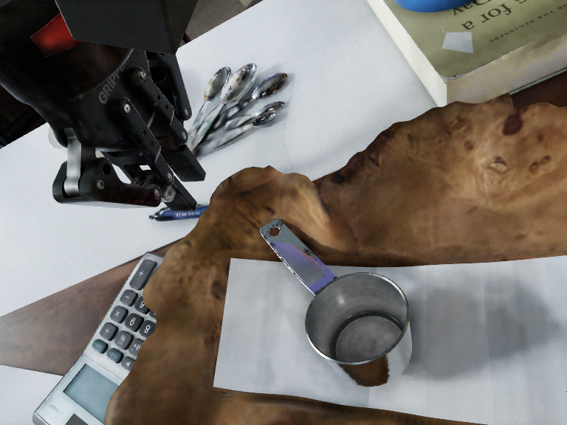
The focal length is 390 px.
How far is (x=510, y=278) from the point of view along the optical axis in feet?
0.665

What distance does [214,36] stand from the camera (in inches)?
19.06

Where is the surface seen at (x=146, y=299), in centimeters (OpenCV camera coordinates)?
(-8.7, 5.5, 24.8)

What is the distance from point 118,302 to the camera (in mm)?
311

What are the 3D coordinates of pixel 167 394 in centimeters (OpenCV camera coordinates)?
(-6.8, 10.7, 22.9)

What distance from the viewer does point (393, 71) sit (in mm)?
333

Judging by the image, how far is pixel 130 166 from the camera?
25.8cm

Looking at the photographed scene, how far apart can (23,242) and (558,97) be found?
51.5 cm

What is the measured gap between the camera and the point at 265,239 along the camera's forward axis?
0.255 metres

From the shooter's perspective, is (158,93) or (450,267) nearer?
(450,267)

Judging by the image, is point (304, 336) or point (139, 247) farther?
point (139, 247)

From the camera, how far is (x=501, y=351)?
192 millimetres

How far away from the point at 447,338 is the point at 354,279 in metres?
0.057

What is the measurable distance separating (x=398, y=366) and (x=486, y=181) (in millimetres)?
110

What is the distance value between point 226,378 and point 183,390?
0.028 metres

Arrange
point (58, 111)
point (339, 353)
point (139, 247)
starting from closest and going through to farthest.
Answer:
point (58, 111) < point (339, 353) < point (139, 247)

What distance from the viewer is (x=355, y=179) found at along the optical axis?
0.769 ft

